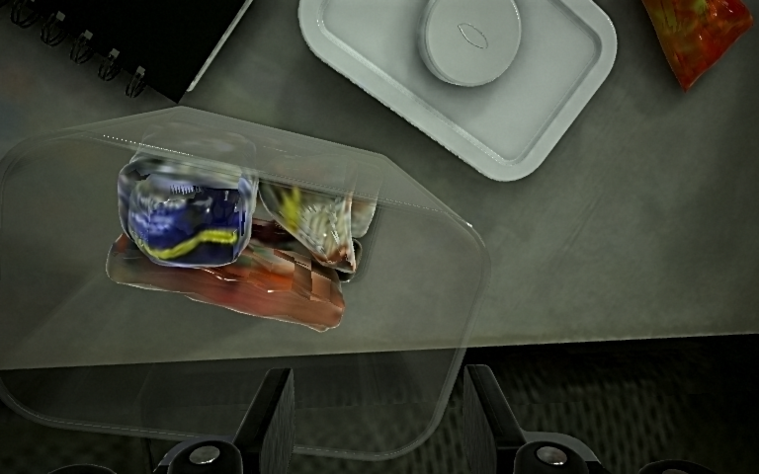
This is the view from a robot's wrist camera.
Query: to get to the black spiral notebook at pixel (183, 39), which way does the gripper go and how far on each axis
A rough figure will do.
Result: Left 0.10 m; up 0.12 m; forward 0.15 m.
Query: Based on the wrist camera, what up or down move of the end effector aligns it with pixel (418, 156)? A rough figure will do.
Result: Up 0.06 m.
Query: Vertically, in the tool's frame, how far is it from the tool tip's line to pixel (73, 65)? A rough figure will do.
Result: Up 0.11 m.
Query: What planar nudge makes the fingers point straight at pixel (137, 457)? A rough figure will do.
Result: Left 0.21 m; down 0.21 m.
Query: Should the end effector go left or right so it's aligned with pixel (418, 156)?
Result: Right.
Query: The gripper needs to line up with pixel (73, 65); what side-to-side move does that take? A rough figure will do.
Result: Left 0.16 m.
Query: How deep is pixel (73, 65) relative to the fingertips, in the gripper's pointing direction? A rough figure will do.
Result: 0.16 m.
Query: how far in front of the tool tip is pixel (137, 457), along the approach
A rough figure will do.
Result: 0.28 m.
